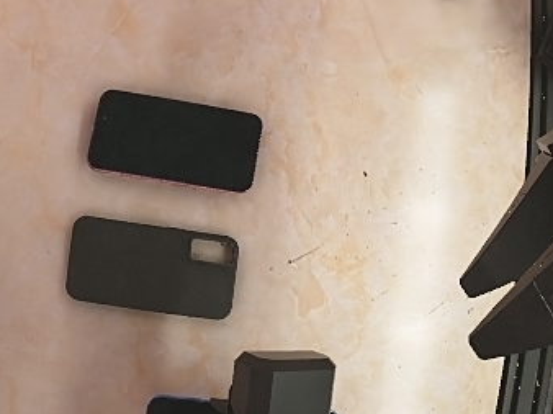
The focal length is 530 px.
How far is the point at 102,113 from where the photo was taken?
1.439 ft

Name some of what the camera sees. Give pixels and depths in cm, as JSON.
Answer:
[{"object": "black phone case", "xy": [169, 287], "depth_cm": 45.1}]

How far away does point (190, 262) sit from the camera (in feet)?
1.49

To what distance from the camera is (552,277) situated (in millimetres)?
156

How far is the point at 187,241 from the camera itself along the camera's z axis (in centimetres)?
45.6

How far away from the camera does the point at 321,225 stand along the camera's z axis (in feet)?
1.59

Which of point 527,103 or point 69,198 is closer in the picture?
point 69,198

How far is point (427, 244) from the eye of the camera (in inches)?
19.65

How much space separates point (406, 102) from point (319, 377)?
1.021ft

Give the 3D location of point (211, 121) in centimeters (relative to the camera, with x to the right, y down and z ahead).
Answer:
(-5.6, -7.3, 45.2)

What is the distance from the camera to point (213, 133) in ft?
1.48

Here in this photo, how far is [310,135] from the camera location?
49.0cm

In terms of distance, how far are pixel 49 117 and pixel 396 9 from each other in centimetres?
35.8

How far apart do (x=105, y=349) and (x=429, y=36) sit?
1.447 feet

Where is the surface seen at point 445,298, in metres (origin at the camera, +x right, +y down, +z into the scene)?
(0.166, 0.091, 0.498)

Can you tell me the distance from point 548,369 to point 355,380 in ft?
0.74
